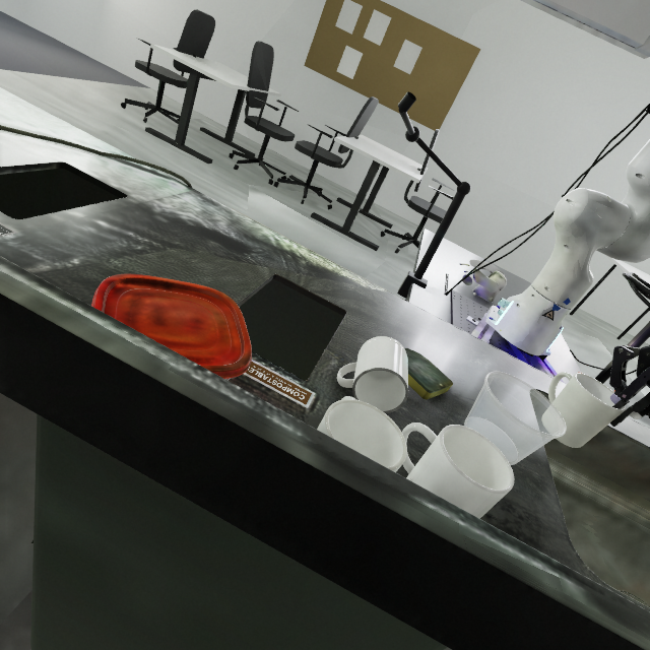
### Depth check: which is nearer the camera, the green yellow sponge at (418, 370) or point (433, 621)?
Point (433, 621).

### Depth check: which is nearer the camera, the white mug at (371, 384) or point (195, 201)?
The white mug at (371, 384).

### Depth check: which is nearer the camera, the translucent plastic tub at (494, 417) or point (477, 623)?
Point (477, 623).

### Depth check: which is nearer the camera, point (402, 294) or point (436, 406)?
Point (436, 406).

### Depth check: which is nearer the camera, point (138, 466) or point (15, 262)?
Point (138, 466).

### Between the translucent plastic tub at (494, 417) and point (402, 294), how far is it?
88.0 cm.

